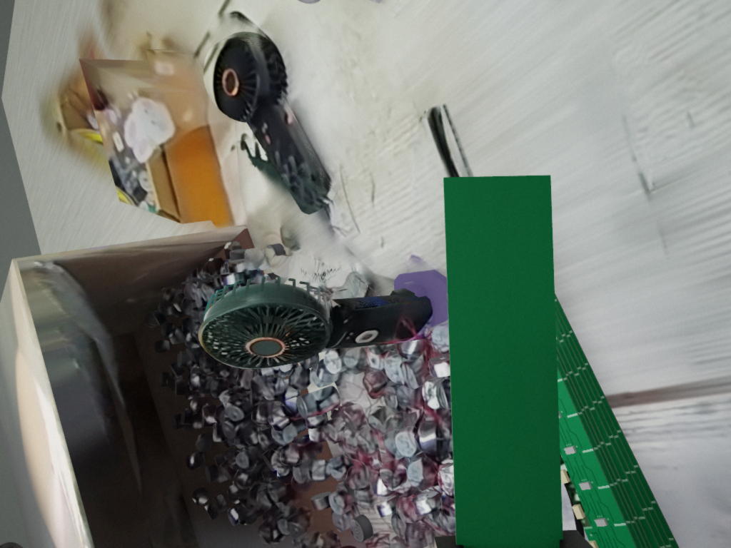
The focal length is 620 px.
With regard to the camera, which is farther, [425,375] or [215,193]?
[215,193]

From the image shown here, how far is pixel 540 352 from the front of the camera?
0.177 metres

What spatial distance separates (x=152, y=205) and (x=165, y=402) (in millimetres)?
484

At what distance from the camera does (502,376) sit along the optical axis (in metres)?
0.177

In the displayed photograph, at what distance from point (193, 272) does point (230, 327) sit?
1.394 ft

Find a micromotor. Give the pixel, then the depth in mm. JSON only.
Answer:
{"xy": [335, 463], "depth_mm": 647}

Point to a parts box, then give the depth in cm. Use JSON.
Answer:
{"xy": [150, 152], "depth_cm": 71.3}

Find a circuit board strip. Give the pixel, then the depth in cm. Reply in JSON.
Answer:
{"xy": [517, 442], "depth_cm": 17.7}

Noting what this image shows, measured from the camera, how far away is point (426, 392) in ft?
1.651

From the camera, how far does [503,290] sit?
0.176m

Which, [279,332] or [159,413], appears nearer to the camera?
[279,332]

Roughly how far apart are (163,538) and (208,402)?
31.4 cm

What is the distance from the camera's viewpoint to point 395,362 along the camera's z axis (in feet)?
1.762

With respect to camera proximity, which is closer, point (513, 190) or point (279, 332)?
point (513, 190)

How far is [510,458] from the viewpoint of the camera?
0.580ft

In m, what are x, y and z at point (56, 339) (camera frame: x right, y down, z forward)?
(-0.504, 0.107, 1.014)

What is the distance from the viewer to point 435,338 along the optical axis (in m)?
0.491

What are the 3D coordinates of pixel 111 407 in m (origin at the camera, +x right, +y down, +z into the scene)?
(-0.452, 0.237, 1.106)

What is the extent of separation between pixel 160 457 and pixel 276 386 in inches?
21.93

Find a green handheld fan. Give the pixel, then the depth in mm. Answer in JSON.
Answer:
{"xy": [280, 316], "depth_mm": 428}

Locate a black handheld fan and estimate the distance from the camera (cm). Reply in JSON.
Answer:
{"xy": [250, 81], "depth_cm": 61.0}

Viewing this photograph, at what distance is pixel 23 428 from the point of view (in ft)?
2.487
